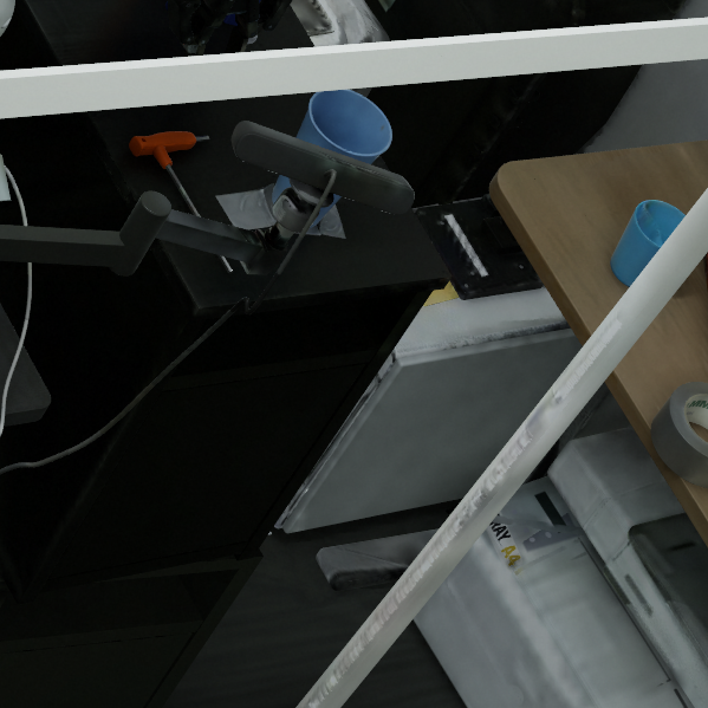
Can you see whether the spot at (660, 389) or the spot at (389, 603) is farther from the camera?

The spot at (660, 389).

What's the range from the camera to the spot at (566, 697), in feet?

17.3 feet.

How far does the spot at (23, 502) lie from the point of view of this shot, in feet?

14.8 feet.

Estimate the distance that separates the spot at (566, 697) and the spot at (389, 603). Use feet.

4.2 feet.

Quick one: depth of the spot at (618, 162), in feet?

16.6 feet.

